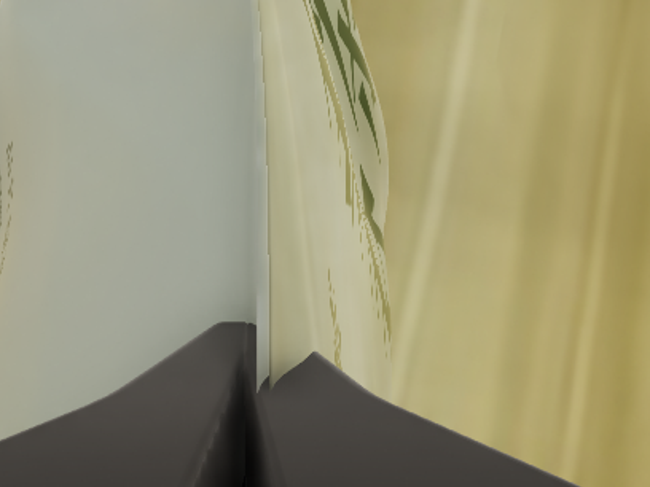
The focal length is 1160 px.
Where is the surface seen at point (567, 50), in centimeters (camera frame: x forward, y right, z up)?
(35.1, 7.2, 5.7)

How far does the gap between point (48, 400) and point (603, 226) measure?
228 millimetres

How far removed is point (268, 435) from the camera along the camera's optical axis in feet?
0.186

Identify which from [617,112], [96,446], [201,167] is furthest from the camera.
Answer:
[617,112]

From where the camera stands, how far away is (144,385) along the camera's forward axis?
69 mm

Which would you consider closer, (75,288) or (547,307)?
(75,288)

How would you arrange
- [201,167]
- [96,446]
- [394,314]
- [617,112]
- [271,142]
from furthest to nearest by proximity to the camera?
[617,112] → [394,314] → [201,167] → [271,142] → [96,446]

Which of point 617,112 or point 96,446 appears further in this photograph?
point 617,112

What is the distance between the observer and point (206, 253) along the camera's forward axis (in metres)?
0.106

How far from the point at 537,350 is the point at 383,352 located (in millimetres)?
140

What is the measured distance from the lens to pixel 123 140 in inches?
5.23

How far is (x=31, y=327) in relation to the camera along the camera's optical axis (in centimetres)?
14.0

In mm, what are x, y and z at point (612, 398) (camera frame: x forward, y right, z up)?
(304, 75, -41)

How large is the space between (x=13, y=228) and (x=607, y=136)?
0.689 ft

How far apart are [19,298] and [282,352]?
86mm

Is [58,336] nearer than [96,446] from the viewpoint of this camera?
No

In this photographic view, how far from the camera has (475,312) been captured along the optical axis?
0.312 meters

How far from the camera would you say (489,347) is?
308mm

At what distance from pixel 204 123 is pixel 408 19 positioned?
0.244 meters

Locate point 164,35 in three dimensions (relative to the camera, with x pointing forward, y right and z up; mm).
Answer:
(141, -19, 25)

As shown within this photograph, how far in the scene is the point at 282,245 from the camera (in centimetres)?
7.8

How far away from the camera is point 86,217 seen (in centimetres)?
13.6
